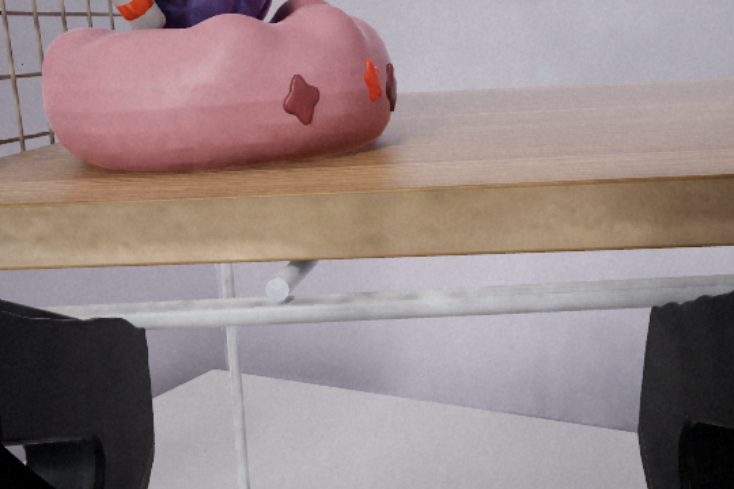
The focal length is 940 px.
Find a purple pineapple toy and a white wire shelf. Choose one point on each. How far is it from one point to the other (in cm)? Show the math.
Purple pineapple toy: pixel (189, 69), depth ≈ 14.5 cm
White wire shelf: pixel (504, 201), depth ≈ 12.4 cm
Offset across the image ≈ 5.1 cm
Depth offset = 14.5 - 12.4 = 2.1 cm
Distance = √(offset across the image² + depth offset²) = √(5.1² + 2.1²) = 5.5 cm
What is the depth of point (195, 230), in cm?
12.9
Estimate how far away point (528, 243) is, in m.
0.125
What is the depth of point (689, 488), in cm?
7.9
